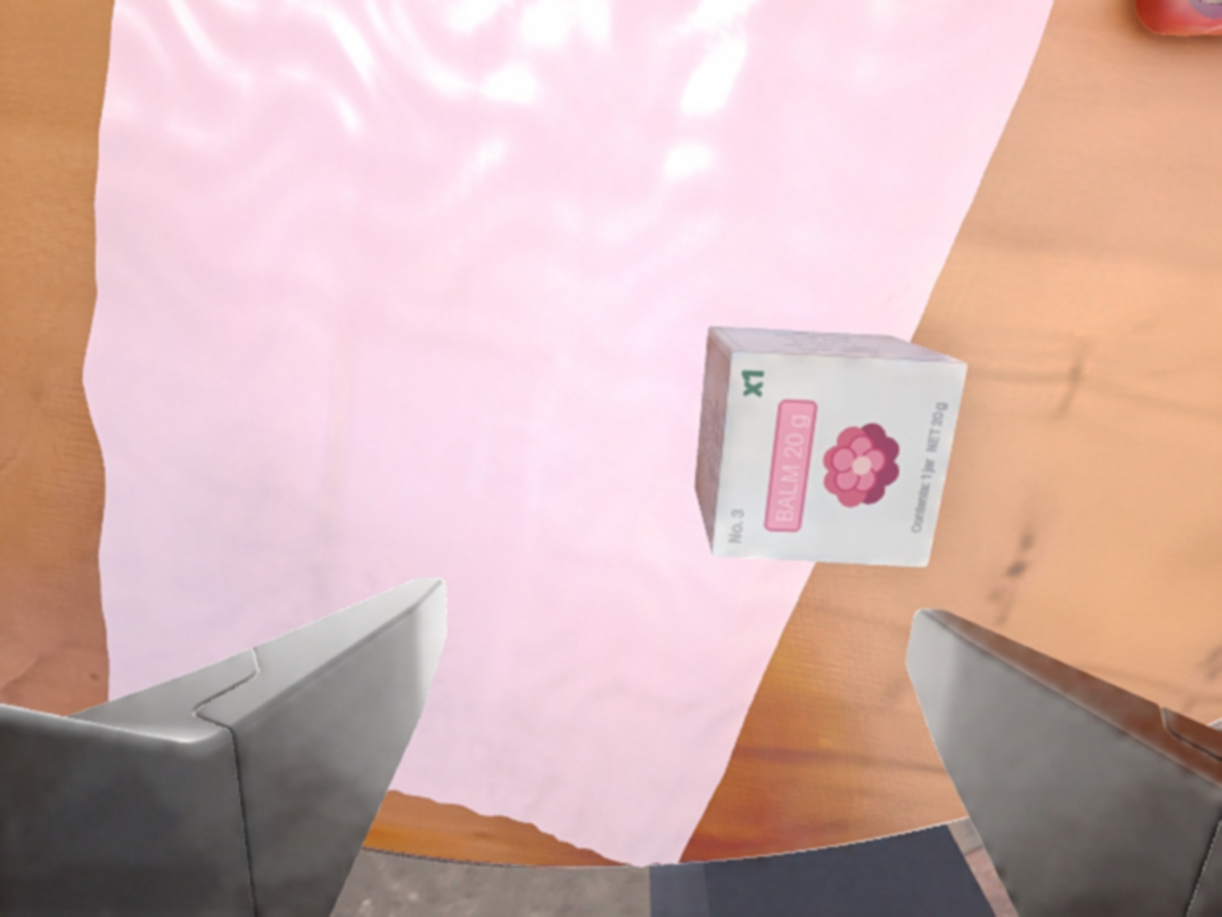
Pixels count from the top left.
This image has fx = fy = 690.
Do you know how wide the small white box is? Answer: approx. 0.054 m
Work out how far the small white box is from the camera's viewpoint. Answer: approx. 0.133 m
